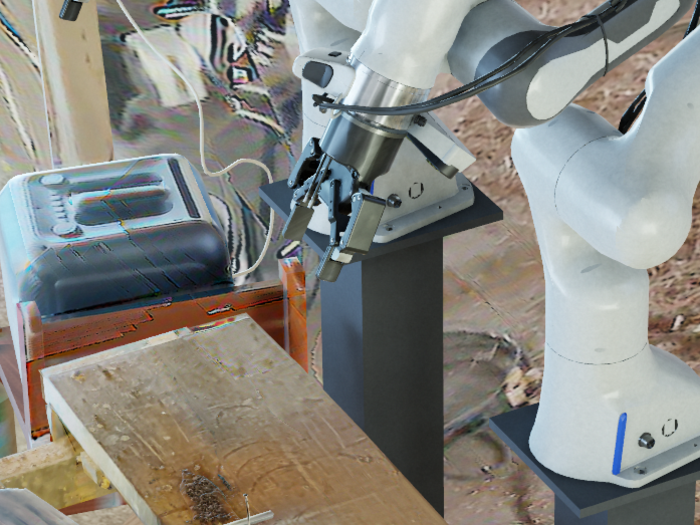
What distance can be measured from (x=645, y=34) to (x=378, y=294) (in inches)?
36.94

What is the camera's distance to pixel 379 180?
424.5cm

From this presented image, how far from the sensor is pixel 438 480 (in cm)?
453.7

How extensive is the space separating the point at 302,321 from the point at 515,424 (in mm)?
967

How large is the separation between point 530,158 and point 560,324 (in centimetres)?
18.3

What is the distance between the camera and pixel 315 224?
4.280m

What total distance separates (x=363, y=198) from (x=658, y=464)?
588 millimetres

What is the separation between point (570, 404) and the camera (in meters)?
3.806

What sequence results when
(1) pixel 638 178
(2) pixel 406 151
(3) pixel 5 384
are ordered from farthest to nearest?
(3) pixel 5 384
(2) pixel 406 151
(1) pixel 638 178

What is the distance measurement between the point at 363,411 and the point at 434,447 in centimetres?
13.3

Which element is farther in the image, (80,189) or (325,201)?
(80,189)

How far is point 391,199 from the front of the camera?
4.264m

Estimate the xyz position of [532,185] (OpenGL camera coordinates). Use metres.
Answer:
(0.193, 0.082, -3.736)

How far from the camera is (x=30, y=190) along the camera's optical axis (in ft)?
16.382

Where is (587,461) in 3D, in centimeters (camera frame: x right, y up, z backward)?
(25.6, -21.5, -382.5)

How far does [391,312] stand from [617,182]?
78.6 centimetres

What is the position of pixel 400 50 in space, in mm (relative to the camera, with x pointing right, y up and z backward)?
(49, 205, -3416)

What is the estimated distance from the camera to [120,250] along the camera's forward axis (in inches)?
190.55

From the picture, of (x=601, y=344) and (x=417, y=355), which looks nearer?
(x=601, y=344)

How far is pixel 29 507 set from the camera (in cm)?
374.0

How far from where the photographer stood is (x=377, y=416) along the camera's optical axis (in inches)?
174.62

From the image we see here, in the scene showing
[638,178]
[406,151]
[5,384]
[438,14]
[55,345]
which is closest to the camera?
[438,14]

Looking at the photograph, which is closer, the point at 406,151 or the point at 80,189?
the point at 406,151
